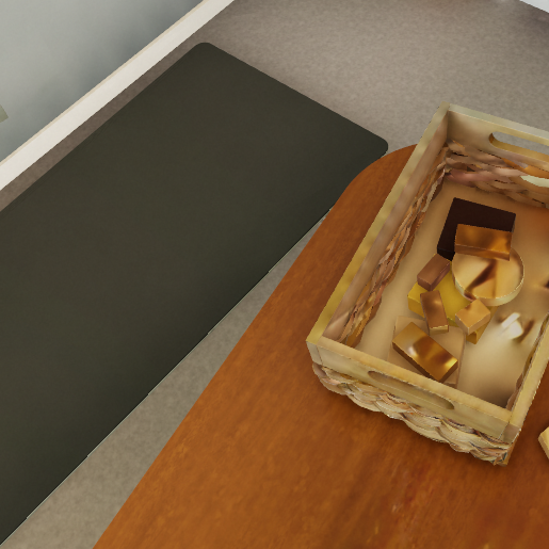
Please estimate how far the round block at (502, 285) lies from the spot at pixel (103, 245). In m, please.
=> Just about 1.331 m.
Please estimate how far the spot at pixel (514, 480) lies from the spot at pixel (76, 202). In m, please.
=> Just about 1.536 m.
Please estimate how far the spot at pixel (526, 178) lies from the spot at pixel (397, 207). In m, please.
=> Just about 0.166 m.
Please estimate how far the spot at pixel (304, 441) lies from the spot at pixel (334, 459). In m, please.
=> Just about 0.035 m.
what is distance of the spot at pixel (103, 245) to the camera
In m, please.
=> Around 1.863 m.
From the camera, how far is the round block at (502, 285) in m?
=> Around 0.697 m.
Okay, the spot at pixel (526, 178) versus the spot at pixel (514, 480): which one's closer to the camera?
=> The spot at pixel (514, 480), by the look of it.
